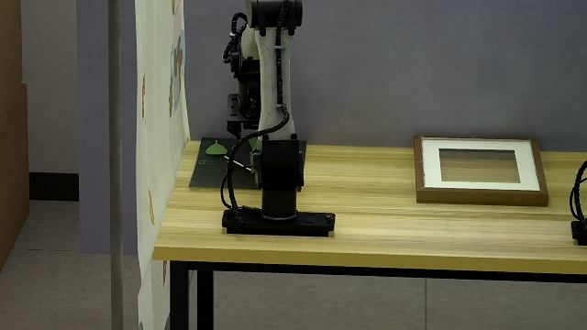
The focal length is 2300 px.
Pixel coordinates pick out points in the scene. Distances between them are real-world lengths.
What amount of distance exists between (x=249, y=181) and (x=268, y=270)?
1.067 feet

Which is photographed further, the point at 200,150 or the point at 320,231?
the point at 200,150

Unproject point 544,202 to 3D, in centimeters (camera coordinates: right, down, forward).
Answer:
(46.1, 6.8, 422.3)

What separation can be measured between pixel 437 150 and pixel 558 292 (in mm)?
1462

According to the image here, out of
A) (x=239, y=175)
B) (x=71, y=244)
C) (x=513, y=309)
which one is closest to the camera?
(x=239, y=175)

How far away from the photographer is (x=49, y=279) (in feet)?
19.226

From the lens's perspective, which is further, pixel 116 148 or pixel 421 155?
pixel 421 155

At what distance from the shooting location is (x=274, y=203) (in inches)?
159.29

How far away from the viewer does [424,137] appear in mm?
4525

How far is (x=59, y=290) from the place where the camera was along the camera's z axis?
227.93 inches

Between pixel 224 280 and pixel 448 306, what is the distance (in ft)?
1.911

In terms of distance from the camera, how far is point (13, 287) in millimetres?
5802

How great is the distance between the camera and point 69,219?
6.282 meters

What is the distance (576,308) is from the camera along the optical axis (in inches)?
225.43

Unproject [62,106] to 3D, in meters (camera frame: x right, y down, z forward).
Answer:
(-0.638, -0.161, 6.347)

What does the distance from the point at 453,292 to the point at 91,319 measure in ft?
3.029

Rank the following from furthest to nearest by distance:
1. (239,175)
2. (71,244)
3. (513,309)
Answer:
(71,244), (513,309), (239,175)

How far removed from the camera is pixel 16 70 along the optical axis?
238.69 inches

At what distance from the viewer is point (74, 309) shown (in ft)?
18.602

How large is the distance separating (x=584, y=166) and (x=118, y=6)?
35.84 inches

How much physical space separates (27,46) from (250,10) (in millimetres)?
2364

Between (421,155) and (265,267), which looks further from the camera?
(421,155)

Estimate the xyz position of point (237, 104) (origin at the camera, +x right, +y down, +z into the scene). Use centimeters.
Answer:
(-10.9, -11.6, 442.2)
